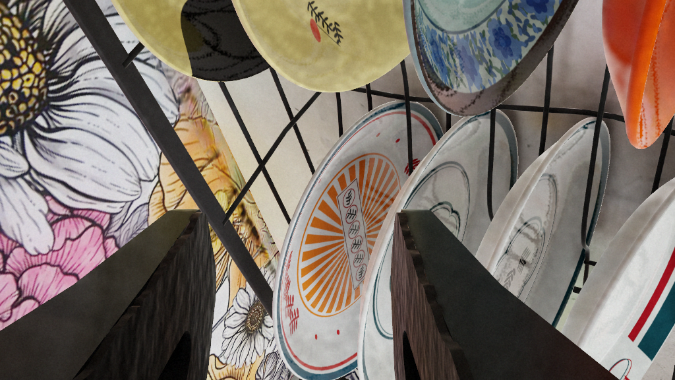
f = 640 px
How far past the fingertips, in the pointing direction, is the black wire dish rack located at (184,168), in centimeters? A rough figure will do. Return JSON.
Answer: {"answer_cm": 17}
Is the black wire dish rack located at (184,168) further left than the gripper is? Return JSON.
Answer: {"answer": true}
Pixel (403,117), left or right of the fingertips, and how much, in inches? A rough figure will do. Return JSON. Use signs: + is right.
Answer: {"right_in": 2}
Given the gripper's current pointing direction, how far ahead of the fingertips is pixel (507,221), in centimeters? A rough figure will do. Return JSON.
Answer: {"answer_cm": 13}
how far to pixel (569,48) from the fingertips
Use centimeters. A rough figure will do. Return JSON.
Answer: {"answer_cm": 27}
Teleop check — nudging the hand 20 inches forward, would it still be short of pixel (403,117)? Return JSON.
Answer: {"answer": false}
